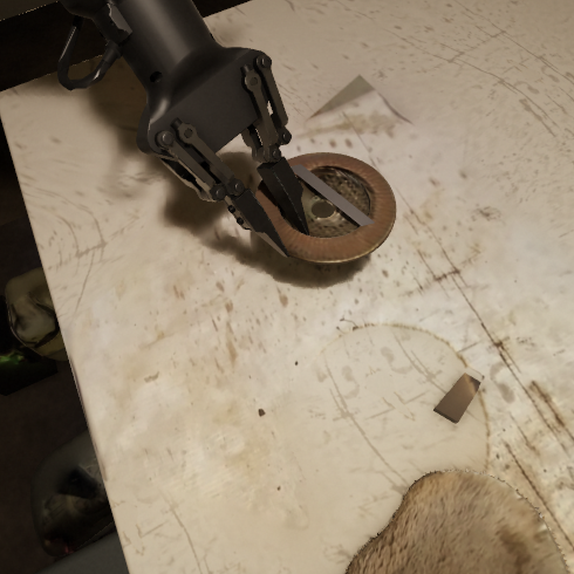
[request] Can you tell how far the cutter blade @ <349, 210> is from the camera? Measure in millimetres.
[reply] Depth: 350 mm.
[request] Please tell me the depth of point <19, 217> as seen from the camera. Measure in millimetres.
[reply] It's 1521 mm away.
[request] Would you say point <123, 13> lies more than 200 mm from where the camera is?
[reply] yes
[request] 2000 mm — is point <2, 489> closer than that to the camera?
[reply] yes
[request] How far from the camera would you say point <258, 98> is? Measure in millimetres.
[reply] It's about 290 mm away.
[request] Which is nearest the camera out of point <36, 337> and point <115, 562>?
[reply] Point <115, 562> sits closer.
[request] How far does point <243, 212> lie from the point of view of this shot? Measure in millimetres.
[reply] It's 309 mm away.
